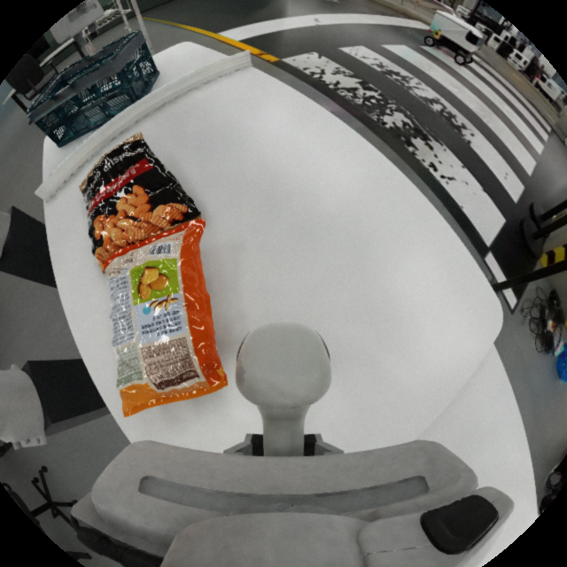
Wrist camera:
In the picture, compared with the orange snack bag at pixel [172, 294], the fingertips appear lower.
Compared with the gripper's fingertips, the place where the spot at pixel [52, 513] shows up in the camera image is lower.
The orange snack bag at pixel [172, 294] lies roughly 17.3cm from the fingertips.
